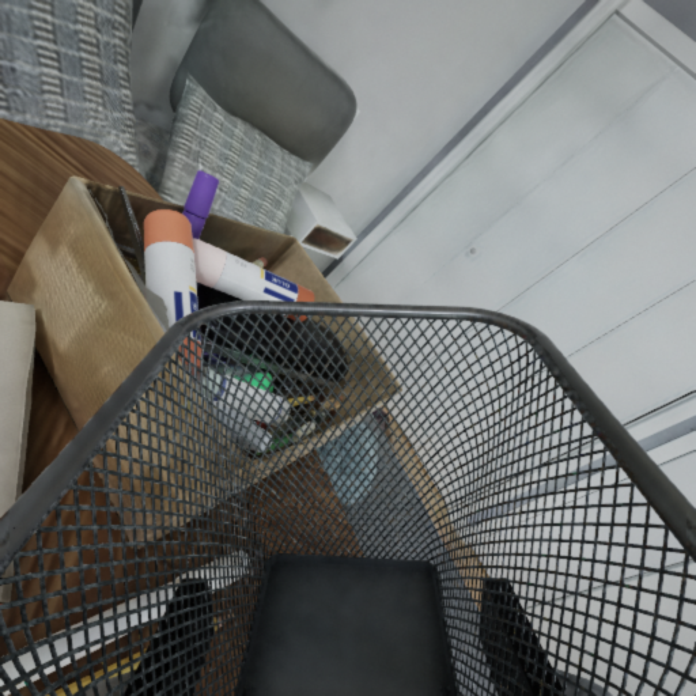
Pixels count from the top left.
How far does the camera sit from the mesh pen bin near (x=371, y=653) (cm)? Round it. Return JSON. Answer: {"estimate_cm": 13}
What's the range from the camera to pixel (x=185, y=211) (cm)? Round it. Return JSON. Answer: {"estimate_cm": 29}
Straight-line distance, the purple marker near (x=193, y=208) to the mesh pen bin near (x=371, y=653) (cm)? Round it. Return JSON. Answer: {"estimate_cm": 28}
